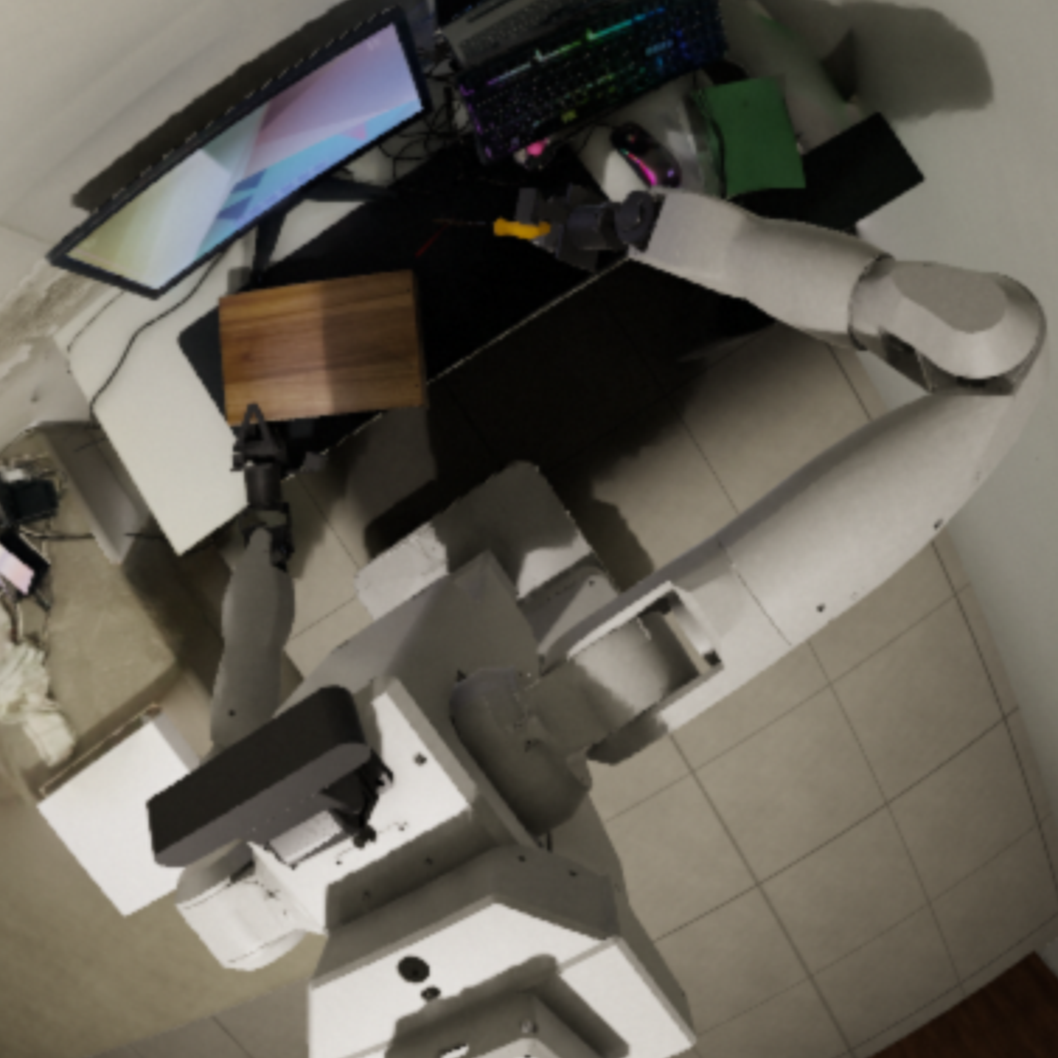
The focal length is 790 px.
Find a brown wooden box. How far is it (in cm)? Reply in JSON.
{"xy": [296, 355], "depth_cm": 117.3}
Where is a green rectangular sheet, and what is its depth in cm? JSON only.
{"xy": [764, 147], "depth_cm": 110.0}
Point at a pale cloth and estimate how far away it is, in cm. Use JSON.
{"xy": [49, 722], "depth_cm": 162.1}
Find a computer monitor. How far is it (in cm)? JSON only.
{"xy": [290, 141], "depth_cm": 96.0}
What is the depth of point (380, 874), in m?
0.578
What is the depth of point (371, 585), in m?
1.798
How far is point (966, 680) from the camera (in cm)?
189.1
